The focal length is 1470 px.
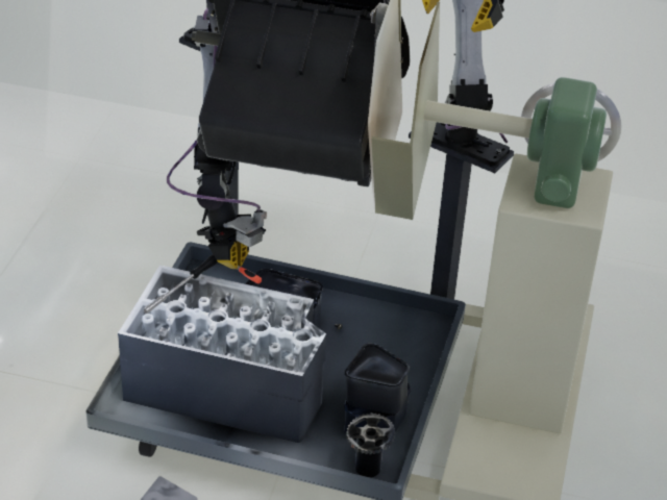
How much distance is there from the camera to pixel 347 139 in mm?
2588

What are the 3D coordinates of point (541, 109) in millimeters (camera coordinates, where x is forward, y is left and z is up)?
(2589, -367, 247)

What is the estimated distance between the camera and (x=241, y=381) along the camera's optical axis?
289.8cm

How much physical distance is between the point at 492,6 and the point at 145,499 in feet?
3.735

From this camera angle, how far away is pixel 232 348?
2.933m

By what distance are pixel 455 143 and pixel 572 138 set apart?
515mm

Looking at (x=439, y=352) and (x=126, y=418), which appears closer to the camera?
(x=126, y=418)

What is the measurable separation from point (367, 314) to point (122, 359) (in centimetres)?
59.7

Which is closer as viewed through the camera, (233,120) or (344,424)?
(233,120)

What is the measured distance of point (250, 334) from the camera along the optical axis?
2951 millimetres

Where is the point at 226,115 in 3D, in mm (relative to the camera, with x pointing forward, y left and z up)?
(2626, 191, 241)

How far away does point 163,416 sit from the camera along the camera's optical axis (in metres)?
2.999

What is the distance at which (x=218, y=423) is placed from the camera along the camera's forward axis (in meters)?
2.988

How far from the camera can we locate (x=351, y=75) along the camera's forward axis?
264.2cm

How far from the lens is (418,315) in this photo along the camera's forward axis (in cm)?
327.6

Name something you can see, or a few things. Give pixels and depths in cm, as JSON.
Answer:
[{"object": "camshaft sprocket", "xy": [380, 435], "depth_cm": 284.0}, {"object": "ratchet wrench", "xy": [211, 259], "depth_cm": 301.3}]

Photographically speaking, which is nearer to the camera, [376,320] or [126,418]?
[126,418]

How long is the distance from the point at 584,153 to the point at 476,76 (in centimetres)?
45.1
